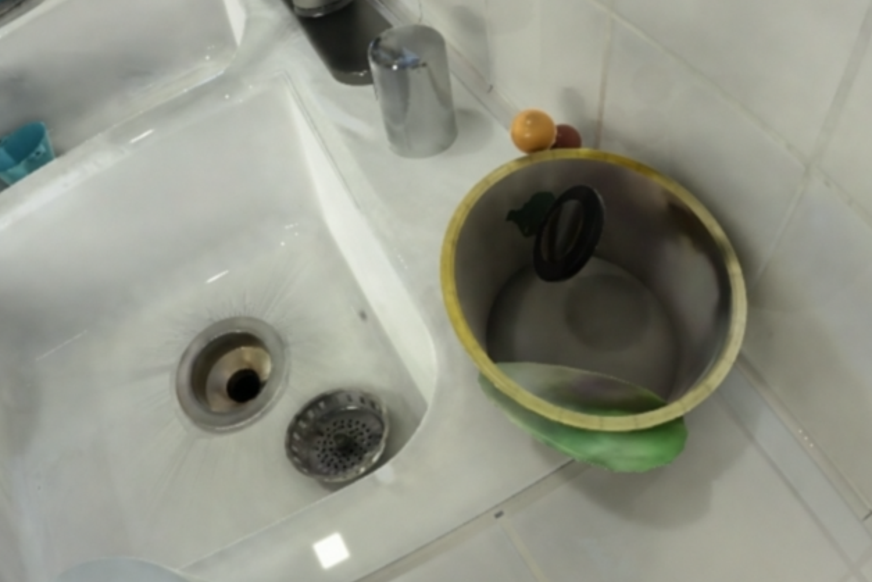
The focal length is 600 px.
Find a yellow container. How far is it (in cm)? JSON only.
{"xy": [618, 316], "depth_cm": 28.1}
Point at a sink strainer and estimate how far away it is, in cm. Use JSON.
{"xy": [338, 431], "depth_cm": 44.7}
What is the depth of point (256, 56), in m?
0.467
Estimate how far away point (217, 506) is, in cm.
43.0
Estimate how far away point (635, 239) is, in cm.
28.0
